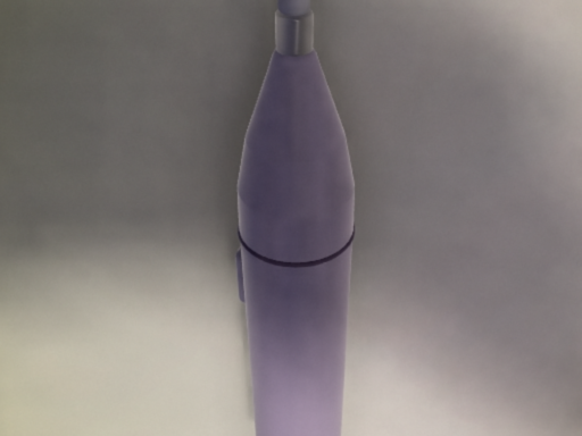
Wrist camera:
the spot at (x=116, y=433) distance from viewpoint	18 cm
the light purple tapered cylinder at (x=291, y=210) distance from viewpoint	11 cm
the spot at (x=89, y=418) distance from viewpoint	17 cm
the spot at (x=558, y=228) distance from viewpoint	14 cm
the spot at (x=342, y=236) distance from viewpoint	11 cm
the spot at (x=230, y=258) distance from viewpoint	14 cm
